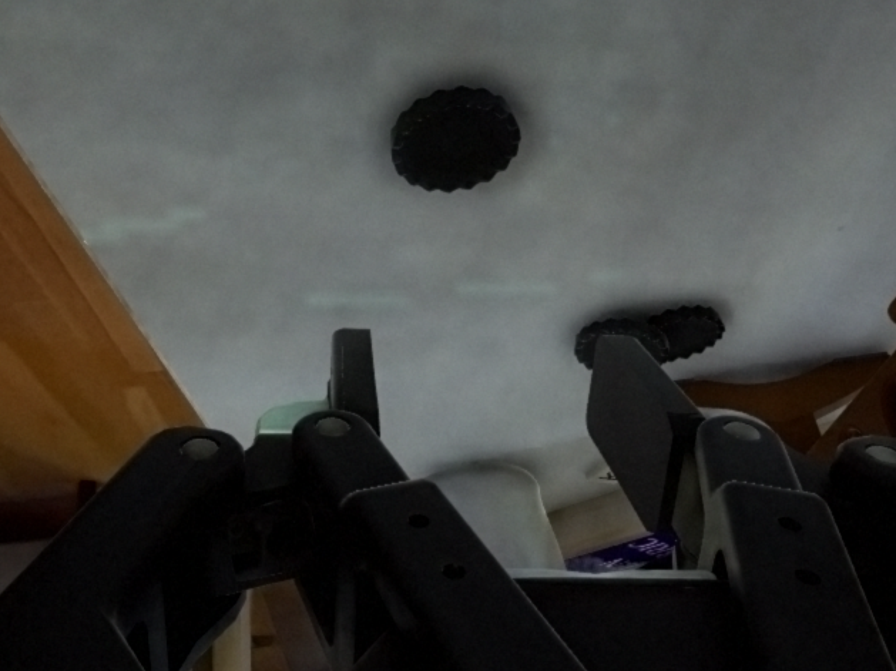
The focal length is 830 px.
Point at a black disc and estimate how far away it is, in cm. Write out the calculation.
Pixel: (422, 138)
Edges: (390, 152), (518, 126)
Size in the image = sqrt((518 - 390)^2 + (152 - 126)^2) = 131 px
Actual size ≈ 3.2 cm
Distance from the camera = focal length * actual size / size in the image = 830 * 3.2 / 131 = 20.3 cm
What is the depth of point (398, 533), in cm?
8.9
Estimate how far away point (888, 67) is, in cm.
20.5
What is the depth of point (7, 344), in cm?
140.1
